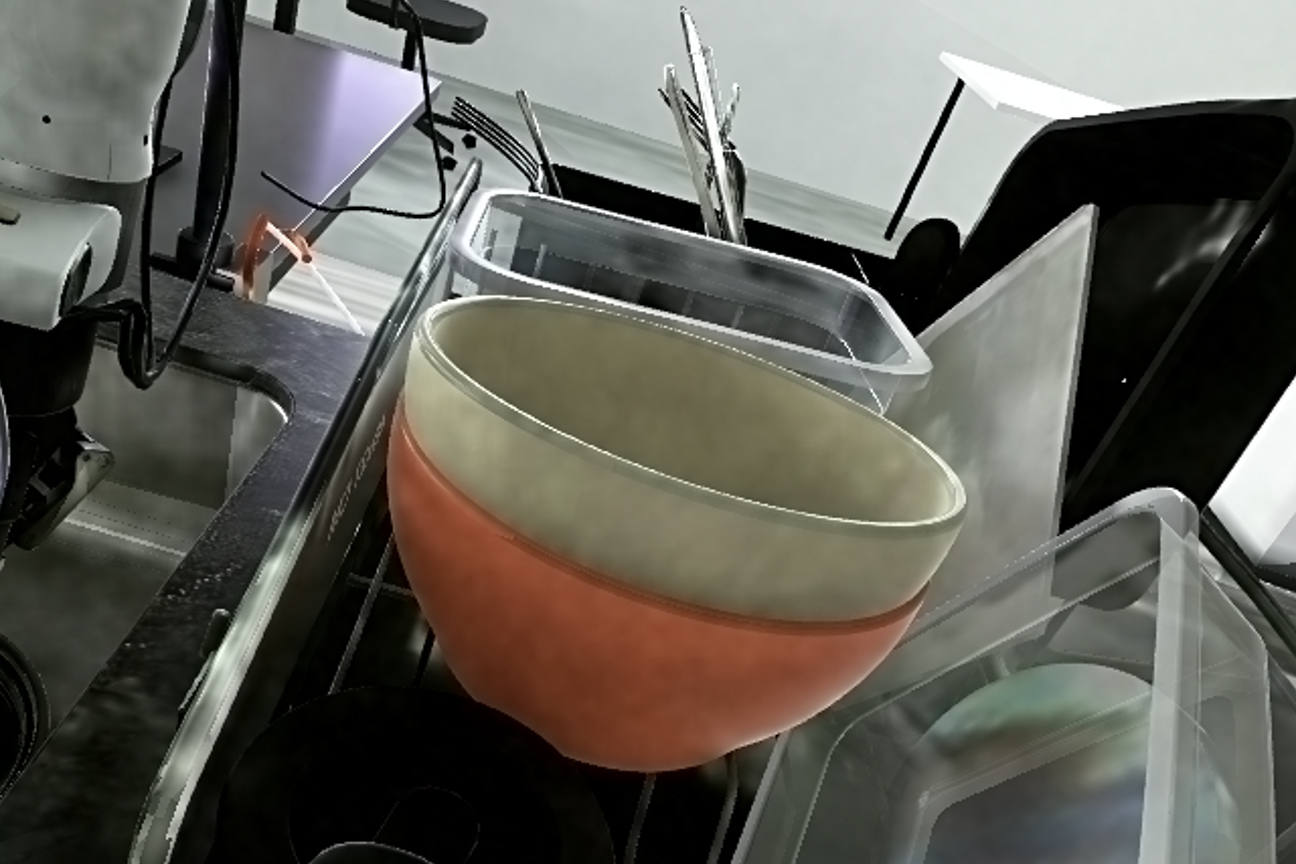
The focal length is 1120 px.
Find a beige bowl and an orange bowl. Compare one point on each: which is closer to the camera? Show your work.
Beige bowl: pixel (802, 478), depth ≈ 35.6 cm
Orange bowl: pixel (766, 676), depth ≈ 25.5 cm
Comparison: 25.5 < 35.6
Closer: orange bowl
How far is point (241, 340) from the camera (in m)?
0.660
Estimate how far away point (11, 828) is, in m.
0.350
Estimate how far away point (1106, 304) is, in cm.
45.5
